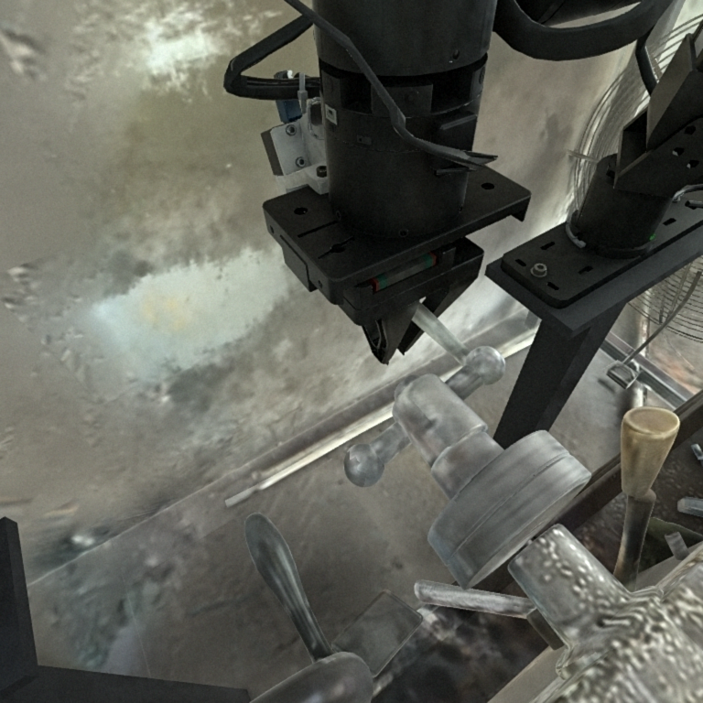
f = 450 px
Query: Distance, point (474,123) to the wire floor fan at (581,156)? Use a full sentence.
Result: The distance of point (474,123) from the wire floor fan at (581,156) is about 112.3 cm.
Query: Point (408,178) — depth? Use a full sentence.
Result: In camera coordinates, point (408,178) has a depth of 15.4 cm.
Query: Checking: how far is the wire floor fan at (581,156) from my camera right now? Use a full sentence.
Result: The depth of the wire floor fan at (581,156) is 106.3 cm.
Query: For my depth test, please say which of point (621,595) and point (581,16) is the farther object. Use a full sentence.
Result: Between point (621,595) and point (581,16), the one lying at greater depth is point (581,16).
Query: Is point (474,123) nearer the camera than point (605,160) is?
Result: Yes
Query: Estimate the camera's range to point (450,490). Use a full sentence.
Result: The estimated depth of point (450,490) from the camera is 16.2 cm.
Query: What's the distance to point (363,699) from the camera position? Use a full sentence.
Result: Point (363,699) sits 16.9 cm from the camera.
